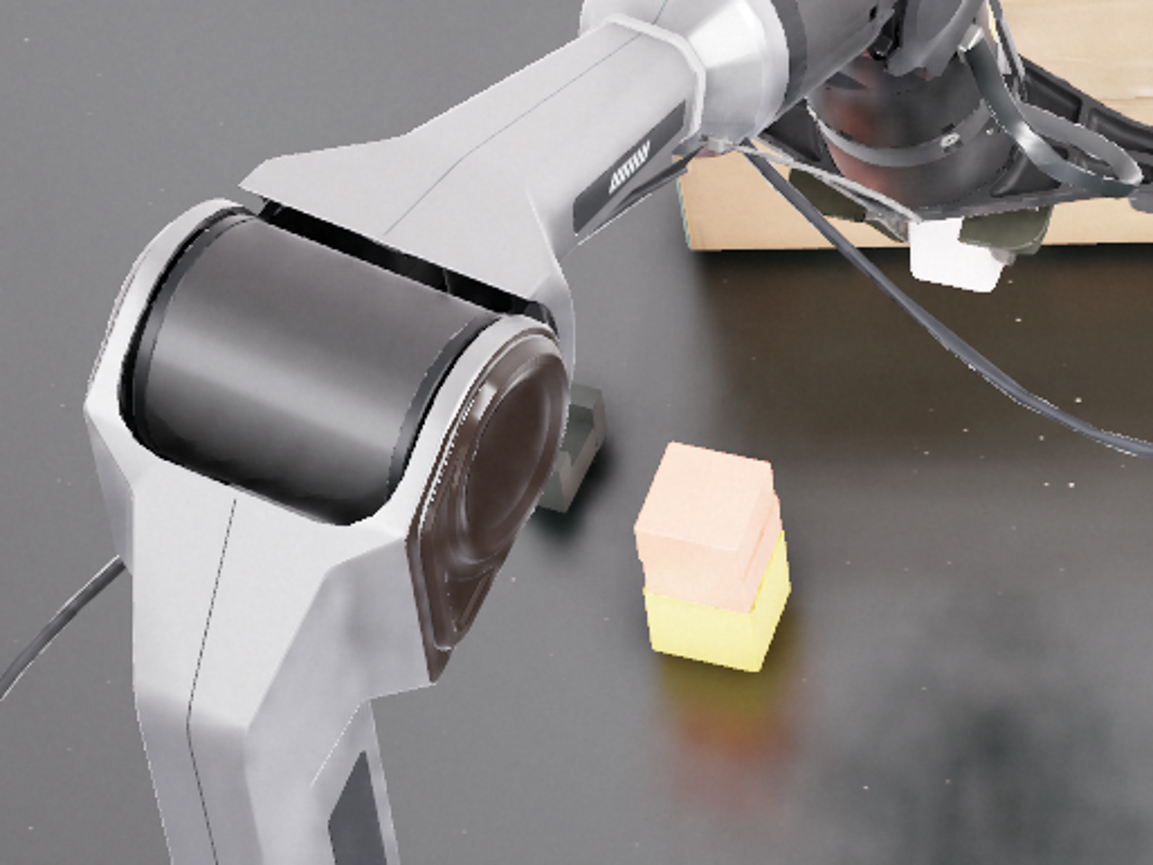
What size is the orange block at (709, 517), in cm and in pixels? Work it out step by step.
Real size: about 4.7 cm
Edge pixels: (691, 602), (724, 454)
Apparent size = sqrt((724 - 691)^2 + (602 - 454)^2) = 152 px
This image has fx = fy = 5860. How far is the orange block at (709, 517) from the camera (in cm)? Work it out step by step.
Depth = focal length * real size / apparent size = 5860 * 4.7 / 152 = 181.2 cm
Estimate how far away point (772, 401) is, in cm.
189.0
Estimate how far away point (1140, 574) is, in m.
1.840
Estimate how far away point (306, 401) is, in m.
1.342
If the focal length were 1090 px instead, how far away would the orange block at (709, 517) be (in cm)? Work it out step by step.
Depth = focal length * real size / apparent size = 1090 * 4.7 / 152 = 33.7 cm
